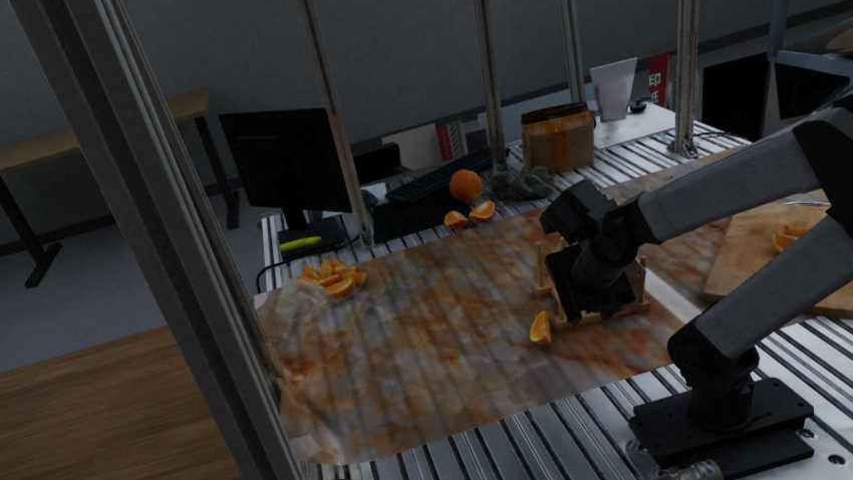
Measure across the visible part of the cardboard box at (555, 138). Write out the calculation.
Real span: about 17.4 cm
Edges: (522, 145), (593, 131)
Span in the image = sqrt((593 - 522)^2 + (145 - 131)^2) = 72 px
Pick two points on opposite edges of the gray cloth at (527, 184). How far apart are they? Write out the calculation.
Real span: about 15.4 cm
Edges: (491, 189), (554, 181)
Span in the image = sqrt((554 - 491)^2 + (189 - 181)^2) = 64 px
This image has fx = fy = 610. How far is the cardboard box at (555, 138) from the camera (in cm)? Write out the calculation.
Depth = focal length * real span / span in the image = 610 * 17.4 / 72 = 147.4 cm
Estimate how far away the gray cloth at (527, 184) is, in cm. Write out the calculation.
Depth = focal length * real span / span in the image = 610 * 15.4 / 64 = 146.8 cm
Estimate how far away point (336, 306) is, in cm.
127.3
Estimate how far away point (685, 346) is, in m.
0.69
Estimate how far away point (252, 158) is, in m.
1.56
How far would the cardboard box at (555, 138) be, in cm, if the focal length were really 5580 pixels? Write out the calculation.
Depth = focal length * real span / span in the image = 5580 * 17.4 / 72 = 1348.5 cm
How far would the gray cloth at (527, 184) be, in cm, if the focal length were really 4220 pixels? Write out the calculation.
Depth = focal length * real span / span in the image = 4220 * 15.4 / 64 = 1015.4 cm
